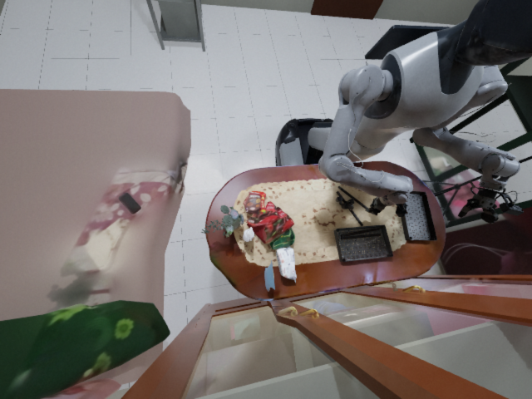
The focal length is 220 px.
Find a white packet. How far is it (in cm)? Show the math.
Pixel: (283, 254)
Opposite edges: (284, 247), (287, 278)
Apparent size = √((287 - 284)² + (278 - 247)²) = 31 px
Actual size ≈ 13.6 cm
Depth = focal length × actual size / apparent size = 220 × 13.6 / 31 = 96.5 cm
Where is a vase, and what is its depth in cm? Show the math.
Pixel: (229, 221)
Opposite edges: (219, 230), (236, 210)
Apparent size = √((236 - 219)² + (230 - 210)²) = 26 px
Actual size ≈ 10.9 cm
Depth = focal length × actual size / apparent size = 220 × 10.9 / 26 = 92.2 cm
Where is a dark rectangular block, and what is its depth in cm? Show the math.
Pixel: (132, 205)
Opposite edges: (121, 195), (137, 211)
Apparent size = √((137 - 121)² + (211 - 195)²) = 23 px
Actual size ≈ 15.8 cm
Depth = focal length × actual size / apparent size = 220 × 15.8 / 23 = 151.1 cm
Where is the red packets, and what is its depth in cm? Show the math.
Pixel: (268, 233)
Opposite edges: (256, 235), (282, 210)
Apparent size = √((282 - 256)² + (235 - 210)²) = 36 px
Actual size ≈ 17.6 cm
Depth = focal length × actual size / apparent size = 220 × 17.6 / 36 = 107.6 cm
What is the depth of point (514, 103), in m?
1.51
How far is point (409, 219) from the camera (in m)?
1.26
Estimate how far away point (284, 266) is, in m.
1.01
